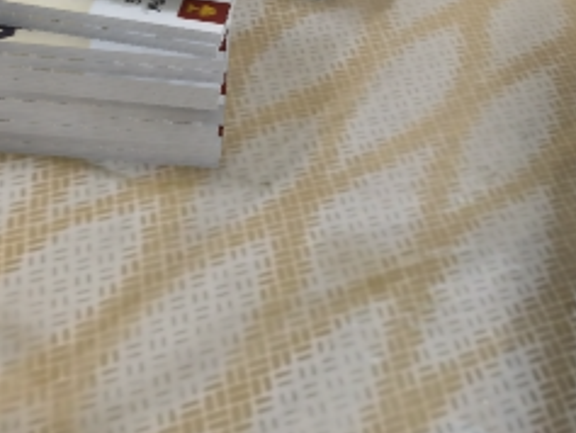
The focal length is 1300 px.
| farthest of the spot at (309, 130) and the spot at (370, 373) | spot at (309, 130) |
| the spot at (494, 242) observed depth (cm) | 88.5 |
| depth margin the spot at (351, 13) over the spot at (324, 280) (cm) | 28.9 |
| the spot at (215, 200) depth (from camera) (cm) | 89.2 |
| camera-to-spot at (472, 349) distance (cm) | 79.8 |
